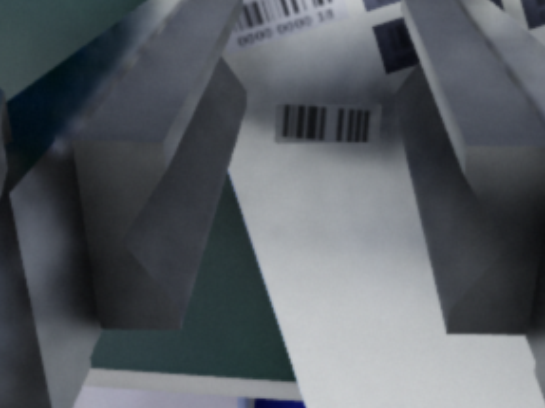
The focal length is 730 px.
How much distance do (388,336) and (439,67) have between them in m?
0.07

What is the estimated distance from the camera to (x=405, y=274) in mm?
128

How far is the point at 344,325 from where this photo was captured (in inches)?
5.14

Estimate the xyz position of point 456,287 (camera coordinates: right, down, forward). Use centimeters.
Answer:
(1.7, 0.8, 6.7)

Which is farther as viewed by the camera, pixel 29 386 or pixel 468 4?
pixel 468 4

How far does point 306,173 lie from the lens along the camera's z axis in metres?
0.13

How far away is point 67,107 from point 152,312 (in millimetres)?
20

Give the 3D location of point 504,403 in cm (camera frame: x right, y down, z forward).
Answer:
(4.2, 3.6, 12.9)

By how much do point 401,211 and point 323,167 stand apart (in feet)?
0.05

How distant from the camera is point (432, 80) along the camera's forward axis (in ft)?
0.26

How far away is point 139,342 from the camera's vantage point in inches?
5.35

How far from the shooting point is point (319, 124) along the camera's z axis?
123 mm

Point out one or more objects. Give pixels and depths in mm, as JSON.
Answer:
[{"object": "small barcode label sticker", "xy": [295, 126], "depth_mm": 124}]

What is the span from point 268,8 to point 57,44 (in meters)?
0.04

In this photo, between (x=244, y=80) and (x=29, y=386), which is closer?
(x=29, y=386)

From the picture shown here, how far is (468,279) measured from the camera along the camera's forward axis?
66 millimetres

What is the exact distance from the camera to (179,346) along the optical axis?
0.444 feet

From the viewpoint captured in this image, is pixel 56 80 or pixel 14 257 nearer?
pixel 14 257
